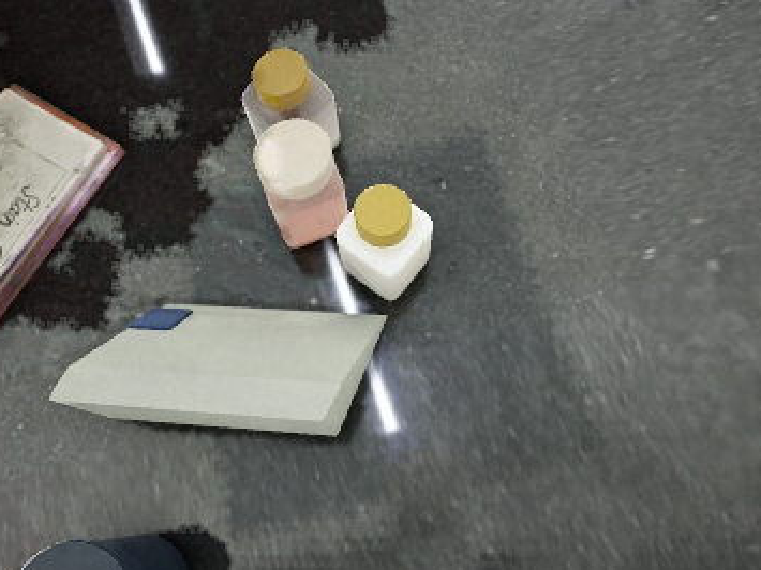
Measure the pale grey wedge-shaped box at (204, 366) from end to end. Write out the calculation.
Actual span ≈ 13.0 cm
Opposite edges: (81, 359), (361, 375)
Span in the image = √((361 − 81)² + (375 − 359)²) = 280 px
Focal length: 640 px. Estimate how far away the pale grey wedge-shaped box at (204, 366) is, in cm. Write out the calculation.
Depth = focal length × actual span ÷ span in the image = 640 × 13.0 ÷ 280 = 29.7 cm
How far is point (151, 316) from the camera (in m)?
0.34
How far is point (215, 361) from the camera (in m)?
0.30
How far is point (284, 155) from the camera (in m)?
0.31
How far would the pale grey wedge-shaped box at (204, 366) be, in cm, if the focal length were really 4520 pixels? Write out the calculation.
Depth = focal length × actual span ÷ span in the image = 4520 × 13.0 ÷ 280 = 209.9 cm
